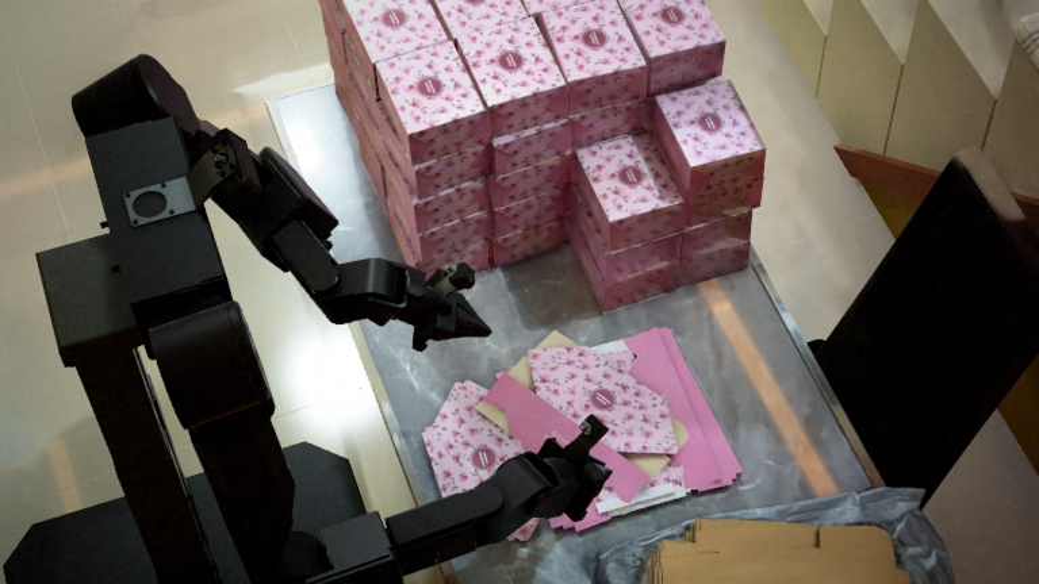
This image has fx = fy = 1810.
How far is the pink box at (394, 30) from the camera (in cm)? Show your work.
Actual size ~ 13.0 cm
Endpoints: (356, 50), (434, 11)
Size in the image = sqrt((434 - 356)**2 + (50 - 11)**2) = 87 px
Distance = focal length * actual size / size in the image = 1810 * 13.0 / 87 = 270.5 cm
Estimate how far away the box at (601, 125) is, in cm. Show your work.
Actual size ~ 11.0 cm
Endpoints: (571, 133), (642, 116)
Size in the image = sqrt((642 - 571)**2 + (133 - 116)**2) = 73 px
Distance = focal length * actual size / size in the image = 1810 * 11.0 / 73 = 272.7 cm
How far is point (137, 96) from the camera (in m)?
2.196
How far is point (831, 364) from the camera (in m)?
2.943
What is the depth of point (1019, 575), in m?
3.258
